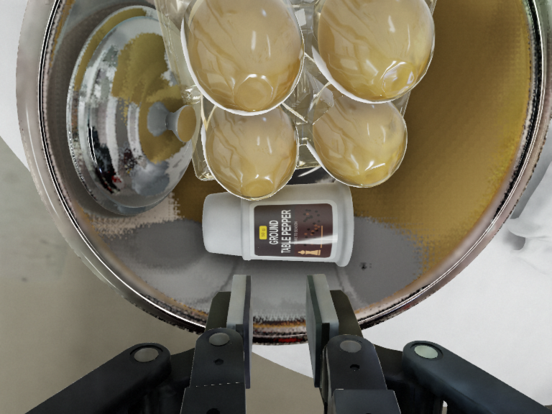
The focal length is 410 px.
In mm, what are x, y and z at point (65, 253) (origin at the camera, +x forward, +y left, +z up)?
(1045, 537, -118)

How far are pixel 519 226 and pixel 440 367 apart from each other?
203 mm

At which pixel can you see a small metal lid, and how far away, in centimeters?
[129,126], 15.3 centimeters

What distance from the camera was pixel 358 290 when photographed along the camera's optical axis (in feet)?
0.68

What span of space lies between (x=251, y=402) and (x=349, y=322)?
1405 millimetres

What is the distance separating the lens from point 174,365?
0.339 ft

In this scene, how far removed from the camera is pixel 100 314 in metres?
1.14

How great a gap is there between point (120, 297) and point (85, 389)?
44.45 inches

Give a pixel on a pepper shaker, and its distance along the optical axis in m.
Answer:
(328, 214), 0.188 m

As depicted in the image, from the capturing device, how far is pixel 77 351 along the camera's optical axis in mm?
1184

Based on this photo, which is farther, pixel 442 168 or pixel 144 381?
pixel 442 168

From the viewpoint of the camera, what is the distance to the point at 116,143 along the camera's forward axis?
15.1 cm

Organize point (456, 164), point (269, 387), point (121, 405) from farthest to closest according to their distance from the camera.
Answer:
point (269, 387), point (456, 164), point (121, 405)

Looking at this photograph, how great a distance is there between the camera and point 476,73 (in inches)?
7.08

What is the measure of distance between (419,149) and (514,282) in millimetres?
163

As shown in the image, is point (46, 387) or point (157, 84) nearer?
point (157, 84)

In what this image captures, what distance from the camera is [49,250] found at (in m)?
1.03

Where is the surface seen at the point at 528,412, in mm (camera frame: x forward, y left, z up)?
(81, -50, -41)

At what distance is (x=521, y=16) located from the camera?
0.488ft
